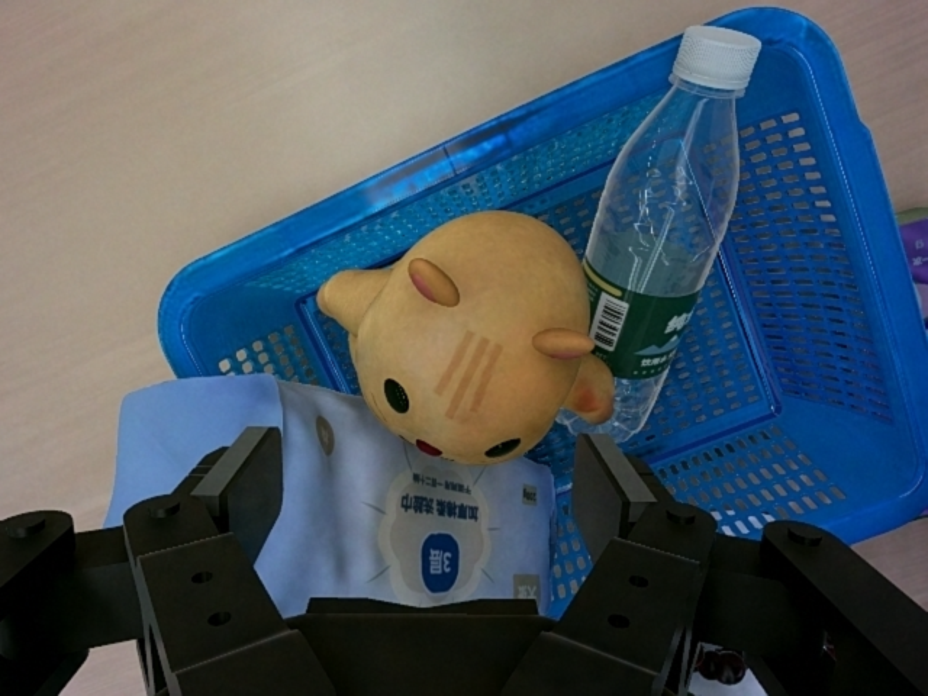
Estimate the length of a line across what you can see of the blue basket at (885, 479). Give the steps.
Real size: about 26.5 cm
Edges: (772, 7), (772, 517)
Size in the image = 517 - 7 = 510 px
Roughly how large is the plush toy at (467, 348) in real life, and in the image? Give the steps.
Real size: about 9.7 cm
Edges: (364, 397), (588, 293)
Size in the image = sqrt((588 - 364)^2 + (397 - 293)^2) = 247 px
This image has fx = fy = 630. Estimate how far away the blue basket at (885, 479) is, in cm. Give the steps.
Distance from the camera = focal length * real size / size in the image = 630 * 26.5 / 510 = 32.7 cm
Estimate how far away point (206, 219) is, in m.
0.41
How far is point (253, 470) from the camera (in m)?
0.13
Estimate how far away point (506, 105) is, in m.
0.39
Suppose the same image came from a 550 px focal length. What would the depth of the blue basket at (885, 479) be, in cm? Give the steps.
Distance from the camera = focal length * real size / size in the image = 550 * 26.5 / 510 = 28.6 cm
